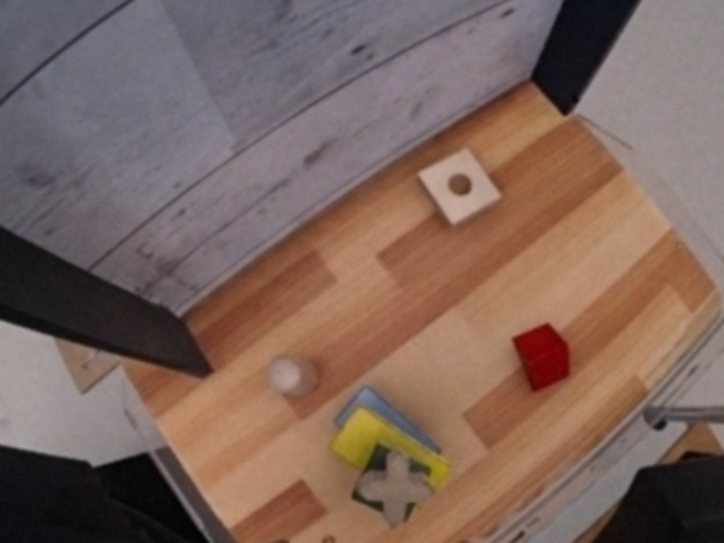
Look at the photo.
Query: If you measured from the camera, would the surface at <197, 410> or the wooden plus at pixel <383, 487> be closer? Tell me briefly.
Result: The wooden plus at pixel <383, 487> is the nearer one.
Query: So how far away from us is the red block at pixel <541, 351> in this picture? Tell me briefly.
Result: Its depth is about 0.29 metres.
Query: Quick one: depth of the wooden square at pixel <449, 211>? Tell me briefly.
Result: The camera is 0.32 metres from the wooden square at pixel <449, 211>.
Query: Depth reading at the surface at <372, 496>? Tell me briefly.
Result: It's roughly 0.19 metres from the lens.
